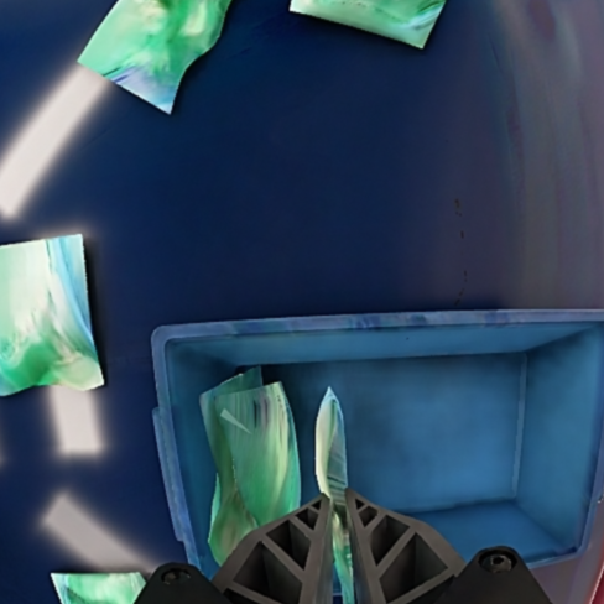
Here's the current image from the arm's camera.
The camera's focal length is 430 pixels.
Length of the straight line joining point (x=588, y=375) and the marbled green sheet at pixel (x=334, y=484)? 96 millimeters.
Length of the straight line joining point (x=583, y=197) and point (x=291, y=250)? 132 millimeters.
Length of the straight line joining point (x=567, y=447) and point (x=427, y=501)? 65 millimeters.
